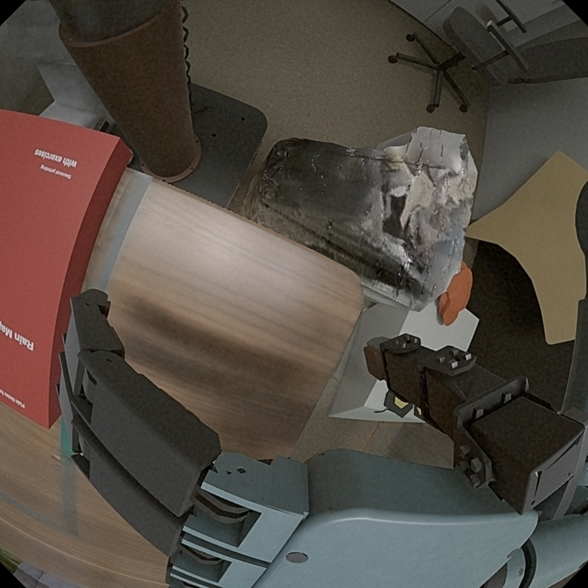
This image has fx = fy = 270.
The segment joining the surface at 307,428 and the surface at 482,262 has a length of 135.2 centimeters.
Measured from the camera, the surface at 364,105 is 110.9 centimeters away.
When the surface at 482,262 and the surface at 284,125 are compared by camera distance, the farther is the surface at 482,262.
The estimated distance from the surface at 364,105 to the surface at 284,125 is 45.3 centimeters.
Measured in 3D, the distance from the surface at 333,141 to the surface at 479,375 is 124.5 centimeters.
